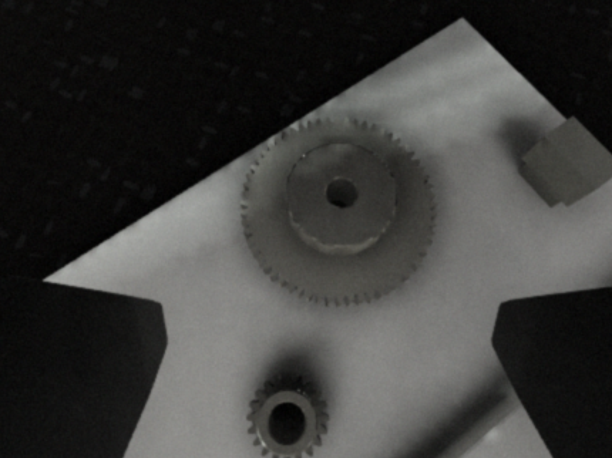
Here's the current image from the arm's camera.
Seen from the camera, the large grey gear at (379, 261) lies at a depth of 14.4 centimetres.
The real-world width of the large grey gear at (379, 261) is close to 6.2 centimetres.
